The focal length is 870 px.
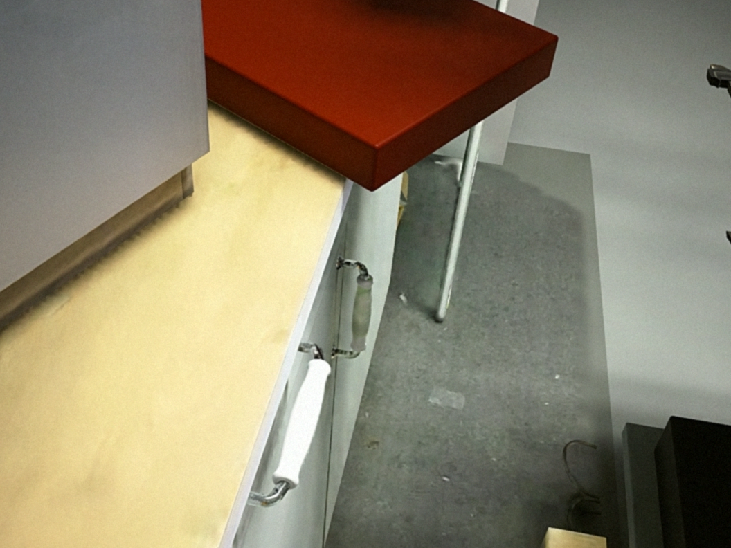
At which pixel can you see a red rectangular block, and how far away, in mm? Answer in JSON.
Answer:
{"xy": [367, 94], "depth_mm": 639}

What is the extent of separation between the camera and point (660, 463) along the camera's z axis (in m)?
1.32

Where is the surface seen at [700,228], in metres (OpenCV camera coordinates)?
(0.817, -0.110, 2.092)

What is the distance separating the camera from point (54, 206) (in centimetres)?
46.6

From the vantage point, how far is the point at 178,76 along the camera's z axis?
0.51 metres

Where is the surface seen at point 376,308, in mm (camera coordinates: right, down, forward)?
(18, 59, 1460)

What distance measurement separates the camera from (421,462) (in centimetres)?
152.0

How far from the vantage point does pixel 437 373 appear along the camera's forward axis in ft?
5.51

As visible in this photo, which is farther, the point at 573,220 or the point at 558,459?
the point at 573,220

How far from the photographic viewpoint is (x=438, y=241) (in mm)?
1981

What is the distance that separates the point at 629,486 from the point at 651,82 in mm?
1652

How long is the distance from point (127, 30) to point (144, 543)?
10.19 inches

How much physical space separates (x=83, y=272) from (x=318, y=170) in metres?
0.18

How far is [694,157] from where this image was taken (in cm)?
232.8

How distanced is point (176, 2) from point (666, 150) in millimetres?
2085

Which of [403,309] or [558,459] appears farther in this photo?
[403,309]

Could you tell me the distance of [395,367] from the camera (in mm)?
1683

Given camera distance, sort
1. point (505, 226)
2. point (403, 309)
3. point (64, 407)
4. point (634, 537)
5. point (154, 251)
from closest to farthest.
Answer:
point (64, 407) < point (154, 251) < point (634, 537) < point (403, 309) < point (505, 226)
